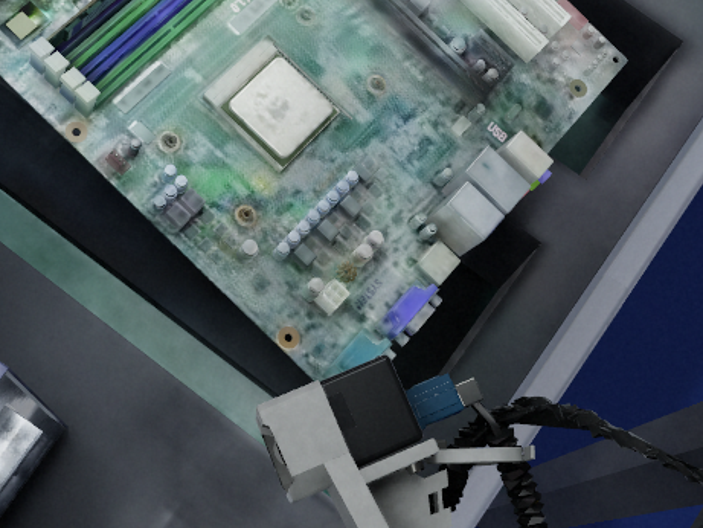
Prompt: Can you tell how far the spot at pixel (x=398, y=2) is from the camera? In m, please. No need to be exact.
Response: 0.60m

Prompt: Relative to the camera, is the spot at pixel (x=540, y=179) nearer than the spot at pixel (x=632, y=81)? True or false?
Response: True

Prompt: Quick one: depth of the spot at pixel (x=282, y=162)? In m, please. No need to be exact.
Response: 0.56m

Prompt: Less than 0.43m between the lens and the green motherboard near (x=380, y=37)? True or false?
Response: False

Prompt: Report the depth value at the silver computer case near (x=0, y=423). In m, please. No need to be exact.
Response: 0.43m

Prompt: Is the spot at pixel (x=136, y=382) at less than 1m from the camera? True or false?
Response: True

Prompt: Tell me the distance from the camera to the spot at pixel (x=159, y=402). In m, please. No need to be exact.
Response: 0.56m

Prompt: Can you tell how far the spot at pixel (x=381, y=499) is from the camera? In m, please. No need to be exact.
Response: 0.39m

